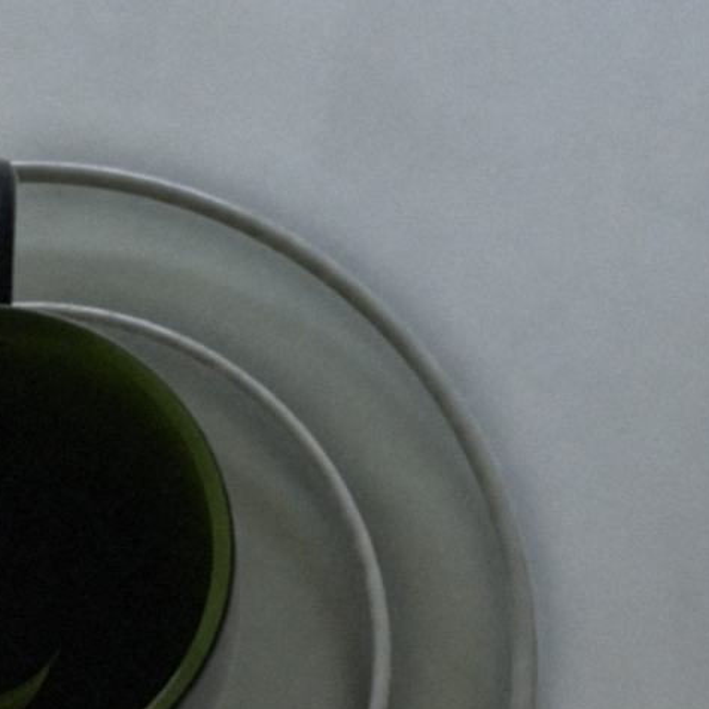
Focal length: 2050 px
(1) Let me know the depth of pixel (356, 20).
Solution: ~54.0 centimetres
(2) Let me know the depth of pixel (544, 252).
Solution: ~52.9 centimetres
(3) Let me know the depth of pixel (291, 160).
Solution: ~52.5 centimetres
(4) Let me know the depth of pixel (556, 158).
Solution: ~53.7 centimetres
